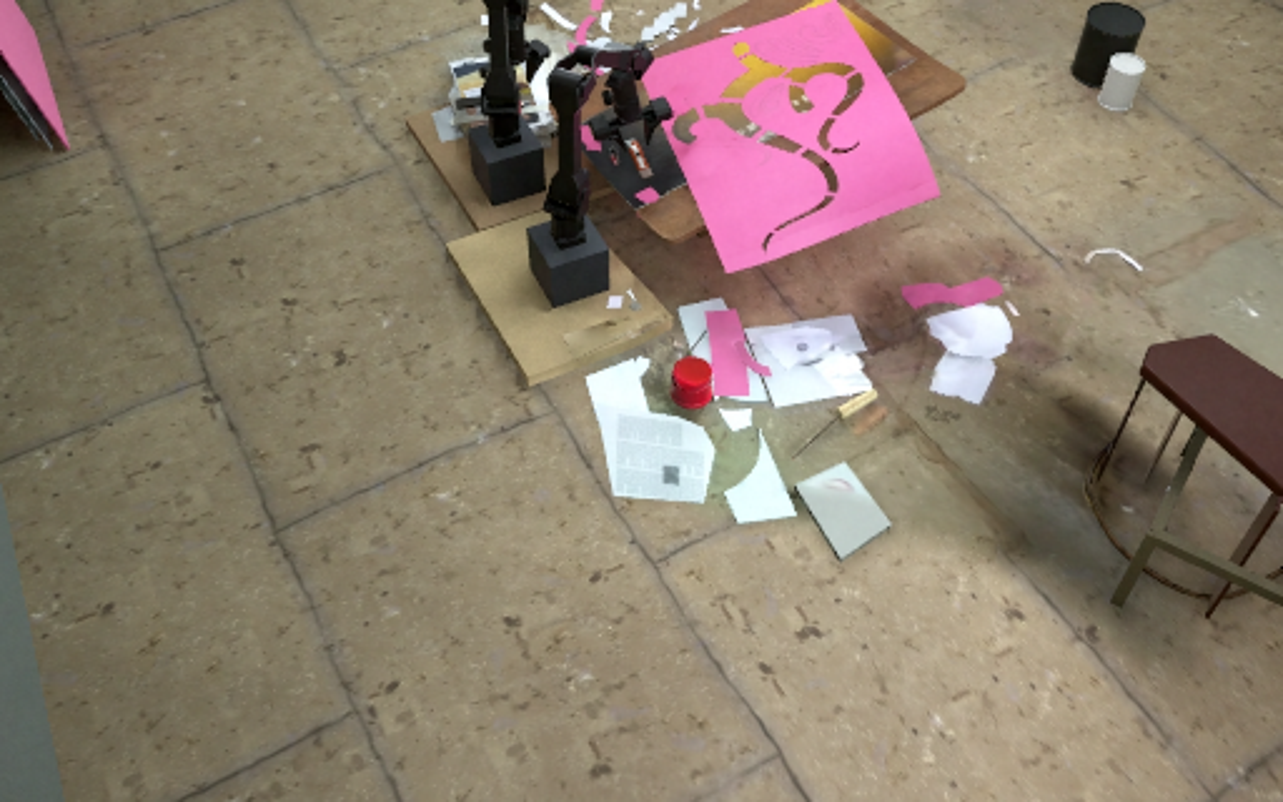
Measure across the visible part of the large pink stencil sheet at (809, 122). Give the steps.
Actual size: about 52.9 cm
Edge pixels: (681, 172), (894, 90)
Size in the image = sqrt((894 - 681)^2 + (172 - 90)^2) = 228 px
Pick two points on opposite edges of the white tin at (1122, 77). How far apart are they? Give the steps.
Actual size: about 14.9 cm
Edge pixels: (1112, 110), (1131, 53)
Size in the image = sqrt((1131 - 1112)^2 + (110 - 53)^2) = 60 px
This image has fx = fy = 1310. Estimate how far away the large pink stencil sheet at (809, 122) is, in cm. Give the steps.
Depth = focal length * actual size / size in the image = 1310 * 52.9 / 228 = 303.9 cm
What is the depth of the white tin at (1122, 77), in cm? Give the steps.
Depth = focal length * actual size / size in the image = 1310 * 14.9 / 60 = 325.3 cm
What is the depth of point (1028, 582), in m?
2.548
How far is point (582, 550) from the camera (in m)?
2.593
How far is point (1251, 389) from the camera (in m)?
2.362
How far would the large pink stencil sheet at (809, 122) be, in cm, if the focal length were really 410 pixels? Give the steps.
Depth = focal length * actual size / size in the image = 410 * 52.9 / 228 = 95.1 cm
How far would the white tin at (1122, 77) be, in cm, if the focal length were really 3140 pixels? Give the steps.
Depth = focal length * actual size / size in the image = 3140 * 14.9 / 60 = 779.8 cm
